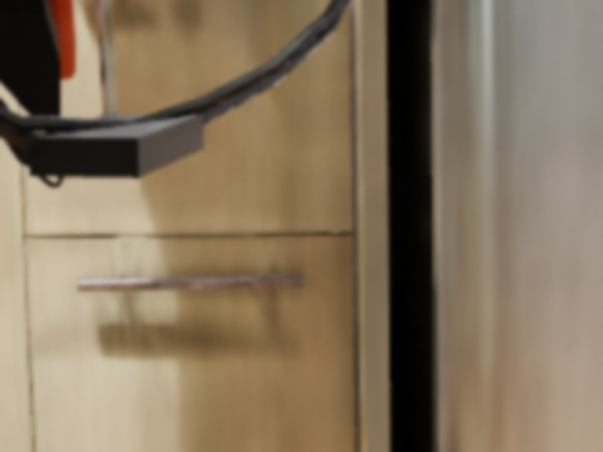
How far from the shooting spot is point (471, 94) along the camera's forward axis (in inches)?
45.17

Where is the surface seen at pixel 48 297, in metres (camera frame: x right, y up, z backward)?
(-0.234, -0.067, -1.355)

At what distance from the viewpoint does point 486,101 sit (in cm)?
114.8

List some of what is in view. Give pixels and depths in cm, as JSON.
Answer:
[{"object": "drawer", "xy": [247, 408], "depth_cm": 137.6}]

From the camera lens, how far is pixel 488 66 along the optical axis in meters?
1.143

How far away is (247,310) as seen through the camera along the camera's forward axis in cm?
135.9

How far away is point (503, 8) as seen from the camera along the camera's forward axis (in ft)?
3.728

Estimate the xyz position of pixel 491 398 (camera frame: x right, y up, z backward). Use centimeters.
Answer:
(14.7, -13.5, -118.8)

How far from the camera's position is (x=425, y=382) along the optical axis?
1320 mm

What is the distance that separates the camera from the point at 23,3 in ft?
2.818

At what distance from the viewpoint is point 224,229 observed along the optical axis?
1349mm

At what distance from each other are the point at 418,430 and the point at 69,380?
33.2 cm
